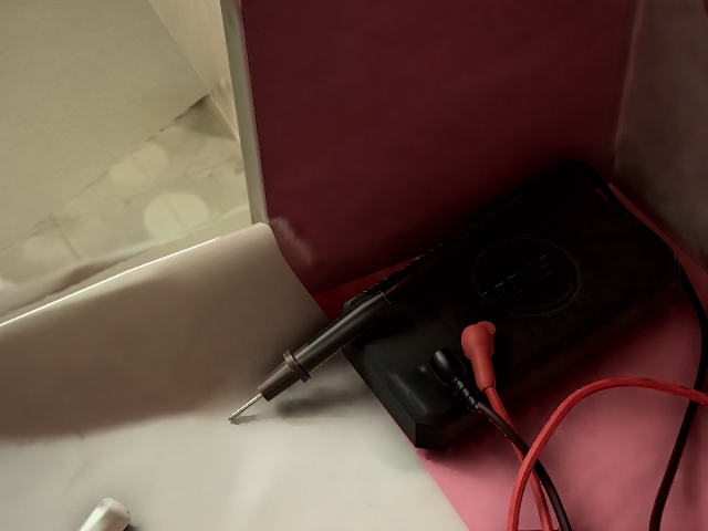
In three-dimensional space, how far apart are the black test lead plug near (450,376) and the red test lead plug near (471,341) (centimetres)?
Taking depth into account, the black test lead plug near (450,376) and the red test lead plug near (471,341) are 1.6 centimeters apart.
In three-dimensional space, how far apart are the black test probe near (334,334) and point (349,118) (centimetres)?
Taking depth into account, the black test probe near (334,334) and point (349,118) are 7.4 centimeters apart.
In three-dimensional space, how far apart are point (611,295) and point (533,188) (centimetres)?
Taking depth into account, point (611,295) and point (533,188) are 5.3 centimeters apart.
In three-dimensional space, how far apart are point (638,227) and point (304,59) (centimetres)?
Taking depth into account, point (638,227) and point (304,59) are 14.8 centimeters apart.
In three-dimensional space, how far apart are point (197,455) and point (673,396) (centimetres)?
Taking depth into account, point (197,455) and point (673,396) are 16.6 centimeters apart.
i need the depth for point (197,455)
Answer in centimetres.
In this image, the depth of point (197,455) is roughly 38.0 centimeters.
